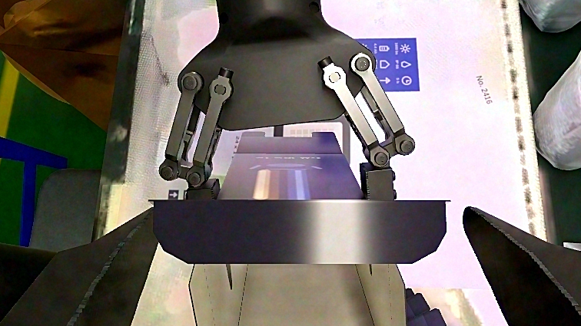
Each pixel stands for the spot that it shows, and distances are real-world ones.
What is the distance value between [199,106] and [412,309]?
0.287 metres

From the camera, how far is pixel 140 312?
16.48 inches

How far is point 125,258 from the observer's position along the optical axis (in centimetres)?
10.1

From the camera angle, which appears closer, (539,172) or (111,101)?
(539,172)

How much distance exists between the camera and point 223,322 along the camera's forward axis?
0.213m

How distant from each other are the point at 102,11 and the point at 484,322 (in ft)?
2.439

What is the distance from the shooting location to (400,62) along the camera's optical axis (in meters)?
0.475

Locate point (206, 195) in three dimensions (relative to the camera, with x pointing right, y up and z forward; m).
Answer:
(-0.042, -0.016, 0.225)

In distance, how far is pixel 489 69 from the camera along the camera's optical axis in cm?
46.9

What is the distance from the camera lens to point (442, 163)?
444 mm

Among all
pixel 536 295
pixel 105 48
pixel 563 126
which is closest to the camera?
pixel 536 295

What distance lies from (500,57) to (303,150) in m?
0.275

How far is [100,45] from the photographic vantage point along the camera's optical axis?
0.756m

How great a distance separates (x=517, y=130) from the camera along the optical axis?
1.476 ft

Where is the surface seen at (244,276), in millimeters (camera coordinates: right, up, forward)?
(-30, -74, 295)

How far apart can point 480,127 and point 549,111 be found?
0.061 m

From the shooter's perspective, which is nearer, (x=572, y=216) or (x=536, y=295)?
(x=536, y=295)
